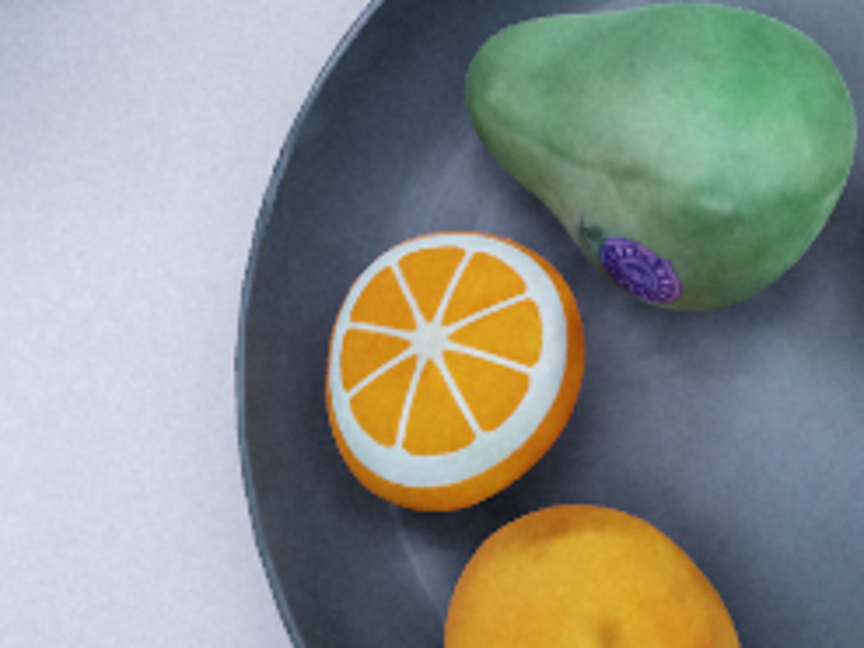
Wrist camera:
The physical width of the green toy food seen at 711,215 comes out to 7 cm.
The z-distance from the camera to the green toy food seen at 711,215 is 18 cm.
